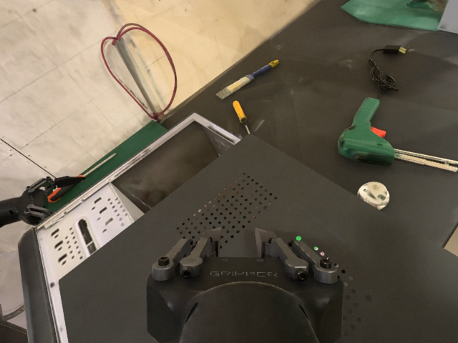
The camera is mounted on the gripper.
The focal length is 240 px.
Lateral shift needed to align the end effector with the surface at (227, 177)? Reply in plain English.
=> The left/right gap between the gripper fingers and the surface at (227, 177) measures 1.1 cm to the left.
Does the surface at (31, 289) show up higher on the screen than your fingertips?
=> No.
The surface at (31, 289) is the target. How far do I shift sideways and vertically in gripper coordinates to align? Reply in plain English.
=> The sideways and vertical offset from the gripper's axis to the surface at (31, 289) is 26.7 cm to the left and 10.3 cm down.
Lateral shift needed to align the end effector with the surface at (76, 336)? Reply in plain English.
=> The left/right gap between the gripper fingers and the surface at (76, 336) measures 17.2 cm to the left.
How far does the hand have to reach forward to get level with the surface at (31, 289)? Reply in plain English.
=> Along where the gripper points, the separation between its tips and the surface at (31, 289) is 7.2 cm.
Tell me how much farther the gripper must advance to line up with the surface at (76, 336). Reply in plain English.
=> Only counting the approach direction, the surface at (76, 336) is forward of the fingertip plane by 1.8 cm.
